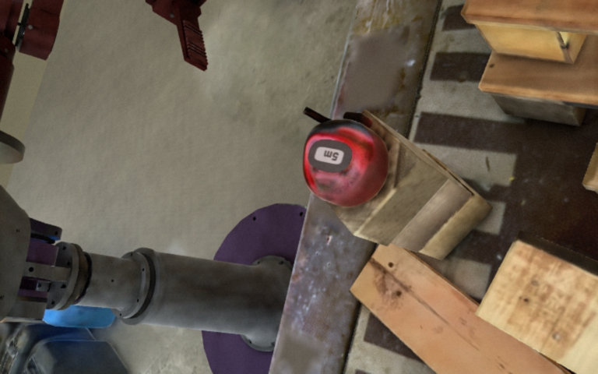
Prompt: Pick the farther one: the wood block at (452, 235) or the red black tape measure at (349, 156).
Response: the wood block

Prompt: Pick the farther one: the brown pallet runner at (561, 80) or the surface at (241, 313).
Response: the surface at (241, 313)

Prompt: Pick the farther one: the surface at (529, 95) or the surface at (256, 216).
Response: the surface at (256, 216)

Prompt: Pick the farther one: the surface at (184, 47) or the surface at (494, 52).
Response: the surface at (494, 52)

